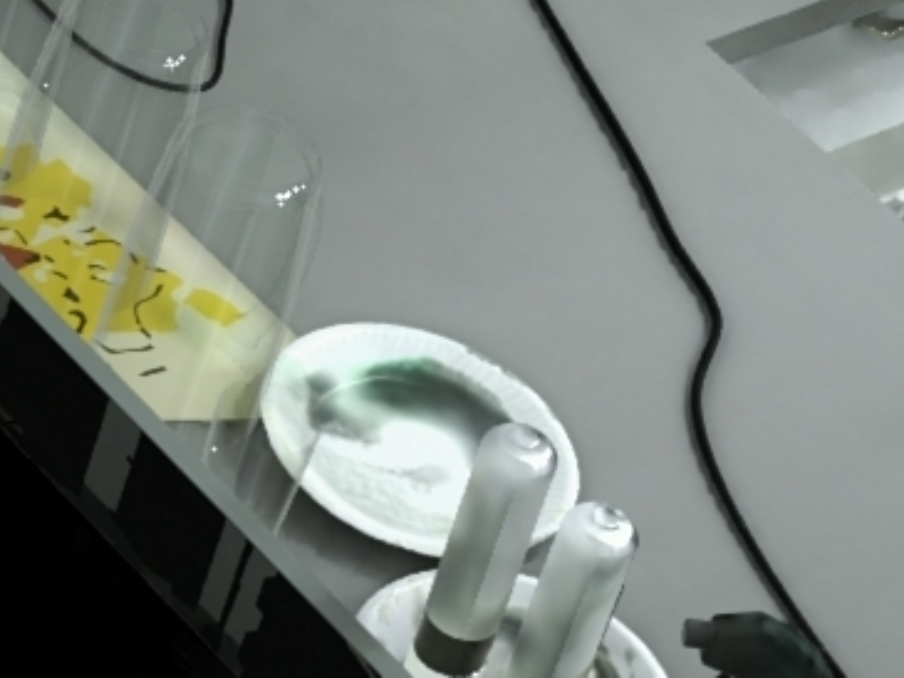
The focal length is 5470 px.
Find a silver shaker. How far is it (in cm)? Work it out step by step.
Pixel: (573, 580)
Edge pixels: (537, 583), (611, 612)
Span in pixels = √((611 - 537)² + (612 - 583)²) = 79 px
Real span ≈ 5.1 cm
Depth = focal length · real span / span in pixels = 5470 · 5.1 / 79 = 353.1 cm
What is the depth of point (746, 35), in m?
4.35
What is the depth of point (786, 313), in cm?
406.3
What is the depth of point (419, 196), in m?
4.06
